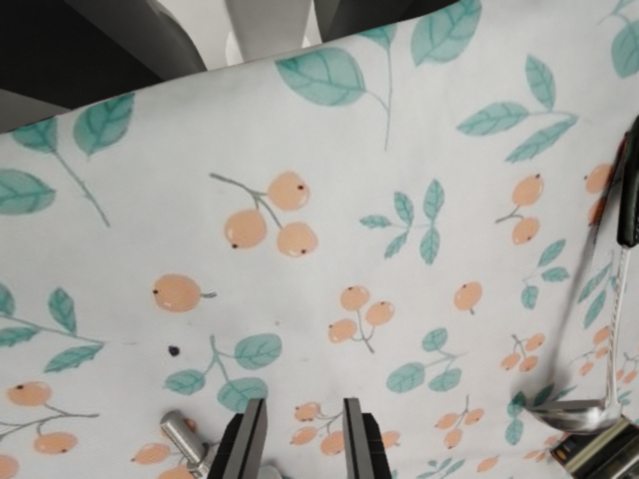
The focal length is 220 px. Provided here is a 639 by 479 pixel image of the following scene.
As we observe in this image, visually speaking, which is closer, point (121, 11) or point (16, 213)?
point (16, 213)

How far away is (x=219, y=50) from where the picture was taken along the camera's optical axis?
581 millimetres

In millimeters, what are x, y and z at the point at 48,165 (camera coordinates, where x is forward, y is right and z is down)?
(95, -118, -32)

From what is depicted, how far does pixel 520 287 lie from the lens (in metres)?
0.173

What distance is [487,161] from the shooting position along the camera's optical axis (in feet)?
0.436

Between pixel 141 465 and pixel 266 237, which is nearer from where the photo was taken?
pixel 266 237

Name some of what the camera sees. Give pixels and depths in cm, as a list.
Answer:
- ladle [599,411]: 17.3 cm
- silver bolt [173,424]: 14.0 cm

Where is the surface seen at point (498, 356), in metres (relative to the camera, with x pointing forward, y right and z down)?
(0.193, 0.158, 0.103)

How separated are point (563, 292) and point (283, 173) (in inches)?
9.78

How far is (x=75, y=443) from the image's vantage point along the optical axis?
140mm

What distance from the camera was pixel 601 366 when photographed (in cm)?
22.7

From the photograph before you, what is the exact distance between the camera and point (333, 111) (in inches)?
4.31

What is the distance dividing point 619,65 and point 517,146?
7.2cm

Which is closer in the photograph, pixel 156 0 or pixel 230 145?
pixel 230 145

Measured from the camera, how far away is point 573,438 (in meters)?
0.250

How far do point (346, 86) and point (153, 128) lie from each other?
9.2cm

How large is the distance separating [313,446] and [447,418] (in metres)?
0.128

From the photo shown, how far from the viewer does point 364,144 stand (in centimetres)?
11.7
